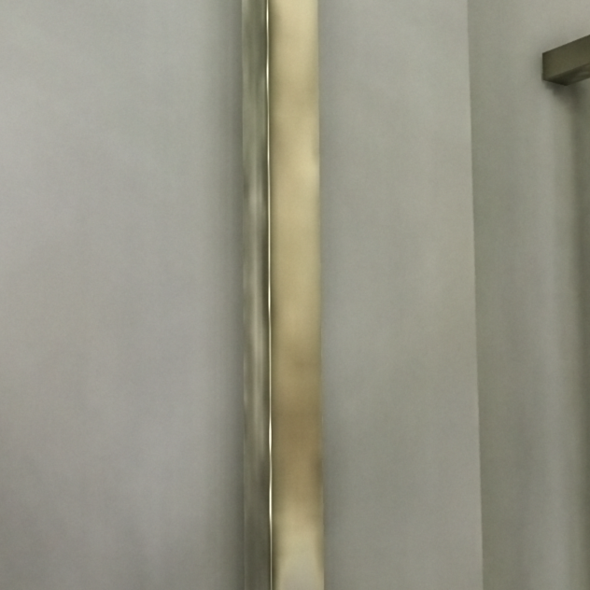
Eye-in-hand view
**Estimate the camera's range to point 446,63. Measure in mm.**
Approximately 259 mm

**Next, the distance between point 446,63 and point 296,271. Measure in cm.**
Approximately 10.1 cm

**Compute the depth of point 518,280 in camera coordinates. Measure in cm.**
Approximately 32.3 cm

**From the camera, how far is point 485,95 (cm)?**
Approximately 32.2 cm

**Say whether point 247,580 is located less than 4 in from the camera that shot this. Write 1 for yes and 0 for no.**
0

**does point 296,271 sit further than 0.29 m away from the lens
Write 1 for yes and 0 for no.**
0

